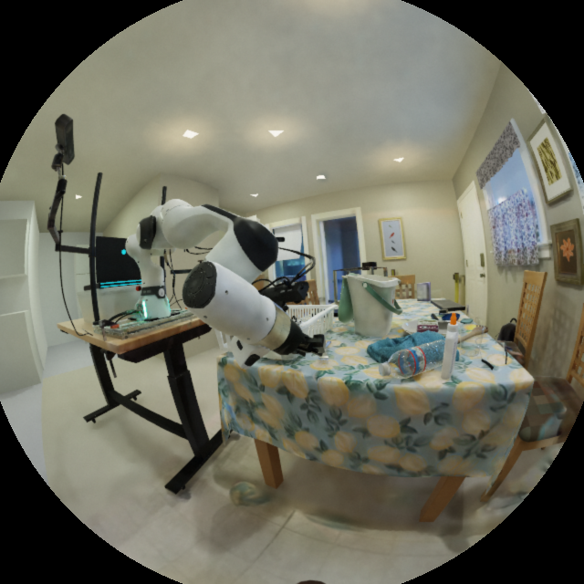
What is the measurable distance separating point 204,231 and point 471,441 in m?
0.825

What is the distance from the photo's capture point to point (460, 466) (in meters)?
0.300

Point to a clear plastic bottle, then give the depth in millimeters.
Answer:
[410,367], 389 millimeters

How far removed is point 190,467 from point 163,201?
1512 millimetres

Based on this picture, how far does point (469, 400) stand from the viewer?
308 millimetres

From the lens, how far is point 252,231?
332mm

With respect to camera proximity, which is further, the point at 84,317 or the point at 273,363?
the point at 84,317

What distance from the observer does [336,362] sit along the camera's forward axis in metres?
0.566

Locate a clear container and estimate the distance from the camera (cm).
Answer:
(467,342), 43.2 cm

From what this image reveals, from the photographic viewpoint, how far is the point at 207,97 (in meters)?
1.140

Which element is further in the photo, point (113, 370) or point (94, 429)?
point (94, 429)

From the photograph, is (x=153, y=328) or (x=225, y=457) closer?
(x=153, y=328)

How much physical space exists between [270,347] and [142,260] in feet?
2.523

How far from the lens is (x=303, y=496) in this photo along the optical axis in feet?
2.188

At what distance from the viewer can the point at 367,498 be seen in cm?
60.0

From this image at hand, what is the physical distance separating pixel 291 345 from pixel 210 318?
0.580ft

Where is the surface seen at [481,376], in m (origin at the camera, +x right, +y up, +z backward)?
(0.428, -0.191, -0.324)

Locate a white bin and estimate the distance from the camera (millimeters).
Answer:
(375, 291), 712 millimeters

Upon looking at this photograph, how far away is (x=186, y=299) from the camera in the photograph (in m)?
0.264

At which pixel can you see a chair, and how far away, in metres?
(530,276), 0.790 metres

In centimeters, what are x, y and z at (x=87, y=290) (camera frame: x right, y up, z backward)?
(-116.3, 0.8, -82.5)
